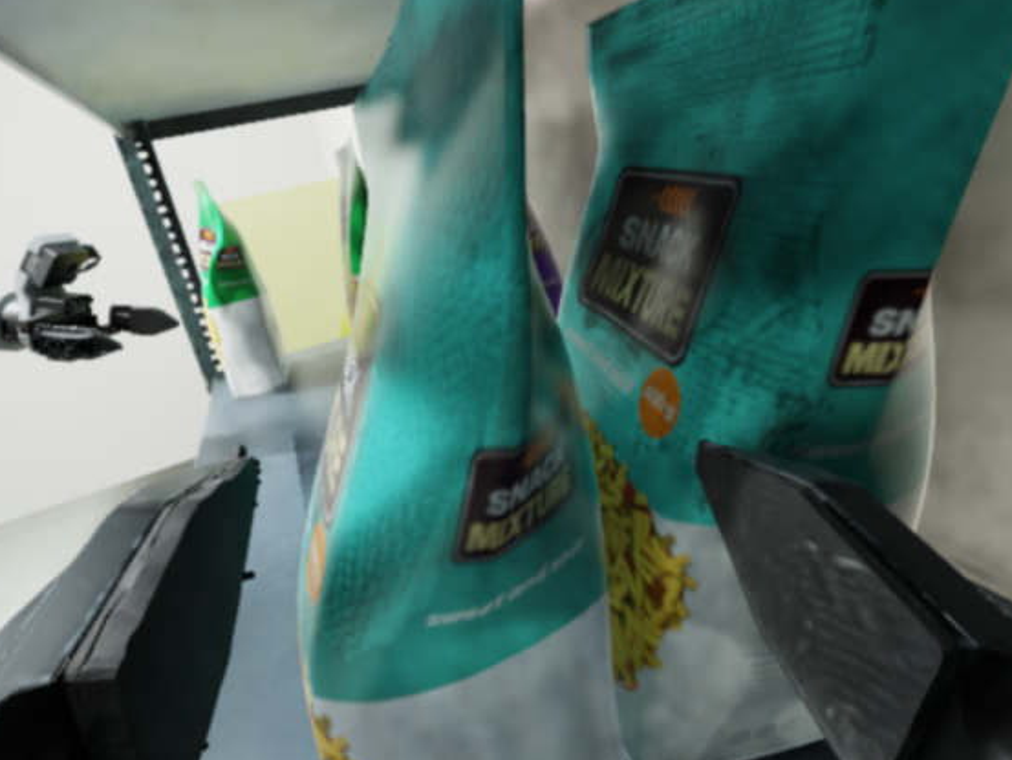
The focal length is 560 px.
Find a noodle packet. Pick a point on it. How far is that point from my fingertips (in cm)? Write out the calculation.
Where the fingertips would meet: at (476, 462), depth ≈ 10.5 cm
Noodle packet: at (233, 288), depth ≈ 69.3 cm
Ahead = object depth − fingertip depth = 69.3 − 10.5 = 58.8 cm
Right of the fingertips ≈ -26.5 cm
Down from the fingertips ≈ -8.9 cm
Total distance = √(ahead² + right² + down²) = √(58.8² + (-26.5)² + (-8.9)²) = 65.1 cm
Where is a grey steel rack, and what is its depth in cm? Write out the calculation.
Location: (169, 262)
Edges: (127, 123), (216, 376)
Size in pixels = √((216 − 127)² + (376 − 123)²) = 268 px
True size ≈ 37.7 cm
Distance from the camera = focal length × true size ÷ size in pixels = 560 × 37.7 ÷ 268 = 78.8 cm
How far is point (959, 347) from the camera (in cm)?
26.0
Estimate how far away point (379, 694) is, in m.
0.122
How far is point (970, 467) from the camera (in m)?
0.270
